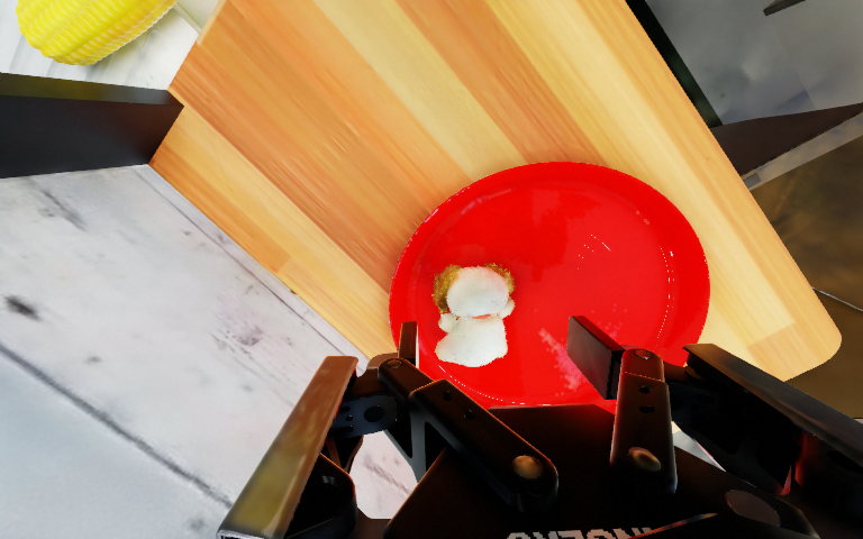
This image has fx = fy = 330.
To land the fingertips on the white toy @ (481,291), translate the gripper 3 millimeters left, 18 millimeters up and 6 millimeters forward.
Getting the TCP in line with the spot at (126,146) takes 197 millimeters left and 93 millimeters up.
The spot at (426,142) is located 108 millimeters from the end effector's fingertips.
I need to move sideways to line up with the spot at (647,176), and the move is 89 millimeters right.
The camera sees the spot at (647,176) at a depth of 179 millimeters.
